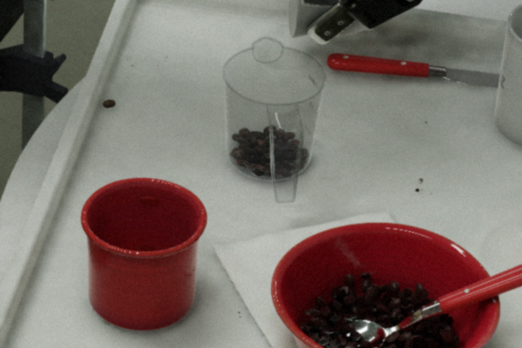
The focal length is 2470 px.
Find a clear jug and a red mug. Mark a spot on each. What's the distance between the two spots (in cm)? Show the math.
Clear jug: at (254, 85), depth ≈ 198.7 cm
Red mug: at (155, 217), depth ≈ 184.2 cm
Difference in the image plane ≈ 12.3 cm
Depth difference = 198.7 − 184.2 = 14.5 cm
Distance = √(difference in the image plane² + depth difference²) = √(12.3² + 14.5²) = 19.0 cm
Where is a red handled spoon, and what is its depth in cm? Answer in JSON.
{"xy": [454, 300], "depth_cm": 177.9}
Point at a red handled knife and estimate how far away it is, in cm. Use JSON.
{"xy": [394, 67], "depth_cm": 209.1}
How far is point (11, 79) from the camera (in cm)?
207.0
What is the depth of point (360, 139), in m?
2.020
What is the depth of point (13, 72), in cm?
206.5
